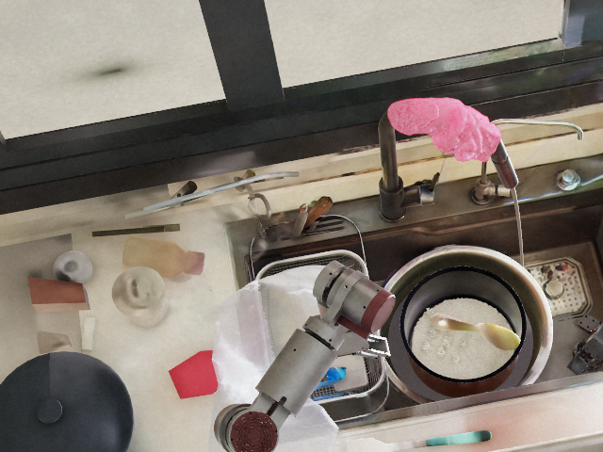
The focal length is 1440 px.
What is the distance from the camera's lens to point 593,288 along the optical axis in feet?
9.387

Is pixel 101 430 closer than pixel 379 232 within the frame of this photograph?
Yes

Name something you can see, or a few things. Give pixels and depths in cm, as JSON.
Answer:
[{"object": "pink towel", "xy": [450, 129], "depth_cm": 235.7}, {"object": "dark tap spout", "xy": [389, 172], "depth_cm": 258.6}, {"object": "mint green handled utensil", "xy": [368, 446], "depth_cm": 253.8}, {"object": "thin steel tap spout", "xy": [547, 123], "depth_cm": 249.1}, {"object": "off-white container", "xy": [145, 297], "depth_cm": 261.0}]

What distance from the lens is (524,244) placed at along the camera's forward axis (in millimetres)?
2877

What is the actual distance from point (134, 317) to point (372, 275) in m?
0.521

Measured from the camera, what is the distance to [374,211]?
2745mm

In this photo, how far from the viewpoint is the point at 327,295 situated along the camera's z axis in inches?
83.07

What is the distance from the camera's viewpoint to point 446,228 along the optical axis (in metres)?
2.770

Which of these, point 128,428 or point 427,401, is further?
point 427,401

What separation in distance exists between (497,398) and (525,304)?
0.326 meters

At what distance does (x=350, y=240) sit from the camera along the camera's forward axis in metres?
2.749

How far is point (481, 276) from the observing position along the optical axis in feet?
9.047

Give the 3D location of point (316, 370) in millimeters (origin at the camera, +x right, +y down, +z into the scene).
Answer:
(21, 207, 2069)

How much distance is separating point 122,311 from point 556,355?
851mm

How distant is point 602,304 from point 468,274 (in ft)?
0.948

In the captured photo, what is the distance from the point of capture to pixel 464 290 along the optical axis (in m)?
2.834

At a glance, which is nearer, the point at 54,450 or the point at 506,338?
the point at 54,450

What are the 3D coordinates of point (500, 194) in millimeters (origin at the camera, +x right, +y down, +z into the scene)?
(374, -59, 2704)
